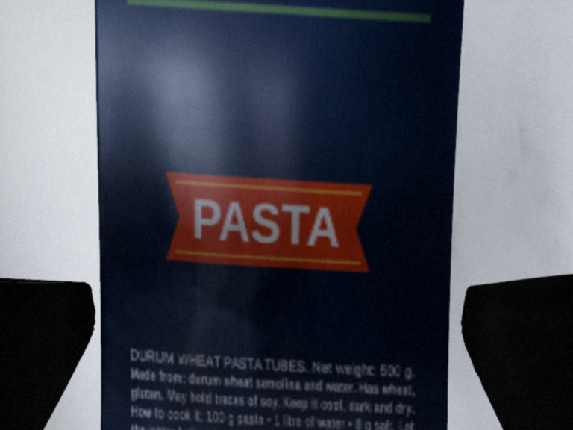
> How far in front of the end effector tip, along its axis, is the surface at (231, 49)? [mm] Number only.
12
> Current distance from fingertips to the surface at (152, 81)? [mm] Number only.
47
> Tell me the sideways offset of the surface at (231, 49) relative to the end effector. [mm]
7 to the left
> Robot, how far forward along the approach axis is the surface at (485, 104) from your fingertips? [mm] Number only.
146
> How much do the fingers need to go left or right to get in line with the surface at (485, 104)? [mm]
104 to the right
